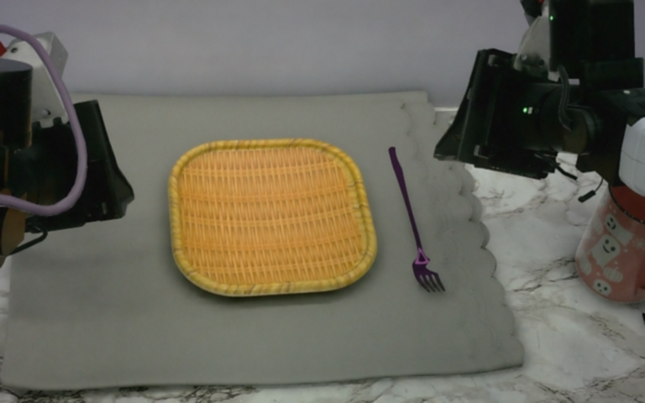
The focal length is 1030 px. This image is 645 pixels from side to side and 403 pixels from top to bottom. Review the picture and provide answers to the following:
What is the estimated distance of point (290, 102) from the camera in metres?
1.171

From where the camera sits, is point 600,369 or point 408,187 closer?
point 600,369

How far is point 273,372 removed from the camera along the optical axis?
0.931 metres

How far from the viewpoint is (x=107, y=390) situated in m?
0.910

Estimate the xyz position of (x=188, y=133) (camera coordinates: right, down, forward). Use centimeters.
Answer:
(-14.6, -7.5, 112.5)

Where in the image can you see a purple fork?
[419, 264]

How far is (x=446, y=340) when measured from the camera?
97.5 cm

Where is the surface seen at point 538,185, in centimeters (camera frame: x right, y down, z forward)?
(23.7, -1.7, 113.3)

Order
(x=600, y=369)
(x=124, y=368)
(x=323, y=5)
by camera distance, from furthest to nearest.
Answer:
(x=323, y=5) > (x=600, y=369) > (x=124, y=368)

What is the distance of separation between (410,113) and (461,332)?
298mm

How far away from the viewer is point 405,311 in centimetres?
99.5

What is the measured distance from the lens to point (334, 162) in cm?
109.4

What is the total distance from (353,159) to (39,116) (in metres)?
0.394

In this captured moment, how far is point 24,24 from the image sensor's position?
1.048 meters

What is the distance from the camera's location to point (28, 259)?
990 millimetres

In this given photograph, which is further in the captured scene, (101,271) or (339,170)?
(339,170)

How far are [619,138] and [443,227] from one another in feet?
1.203

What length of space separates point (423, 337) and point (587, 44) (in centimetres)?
33.2

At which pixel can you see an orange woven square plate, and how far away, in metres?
(309, 206), 1.063 metres
